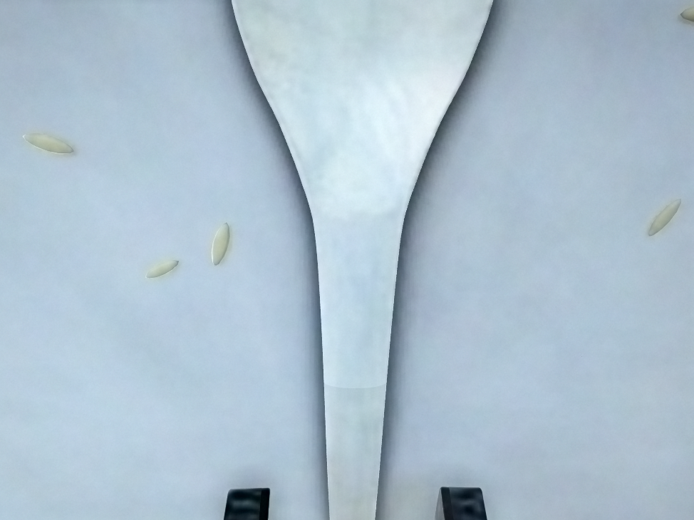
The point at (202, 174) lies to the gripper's left.
